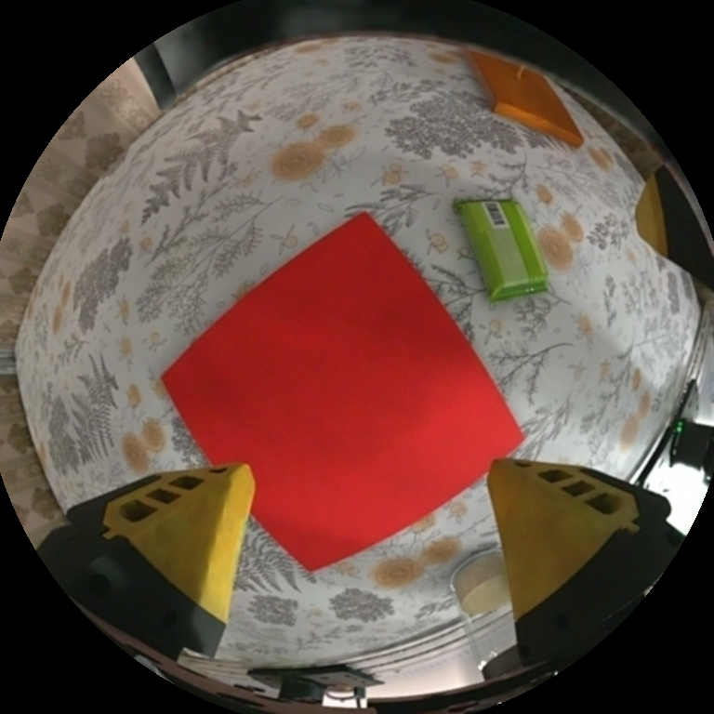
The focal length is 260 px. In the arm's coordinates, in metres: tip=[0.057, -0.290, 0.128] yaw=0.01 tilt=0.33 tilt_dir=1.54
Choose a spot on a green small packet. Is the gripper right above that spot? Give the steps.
Green small packet: pixel (504, 244)
Going straight down, the gripper lands at: (369, 432)
Error right in the picture ~ 0.090 m
Error up in the picture ~ 0.116 m
Picture right, in the arm's axes = (cos(yaw), sin(yaw)) = (cos(0.01), sin(0.01)) = (1.000, 0.010)
Picture up, in the arm's axes = (-sin(yaw), cos(yaw)) = (-0.010, 1.000)
Move = error right * picture right + error up * picture up = 0.090 * (1.000, 0.010) + 0.116 * (-0.010, 1.000) = (0.089, 0.117) m
Target = tip + move = (0.057, -0.290) + (0.089, 0.117) = (0.146, -0.173) m
Length of the move = sqrt(0.089**2 + 0.117**2) = 0.147 m
Lined up (within 0.02 m)? 0.147 >= 0.02, so no
